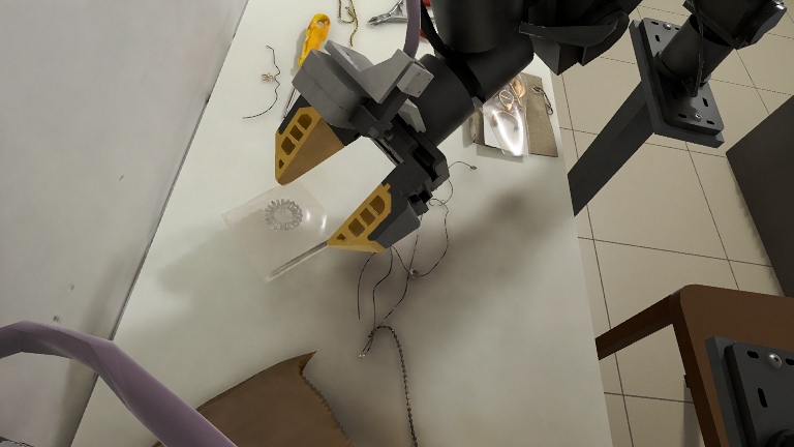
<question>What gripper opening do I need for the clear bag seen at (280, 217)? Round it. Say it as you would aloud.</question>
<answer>Seven centimetres.</answer>
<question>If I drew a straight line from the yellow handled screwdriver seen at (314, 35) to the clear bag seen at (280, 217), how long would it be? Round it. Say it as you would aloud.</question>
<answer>Twenty-seven centimetres.</answer>
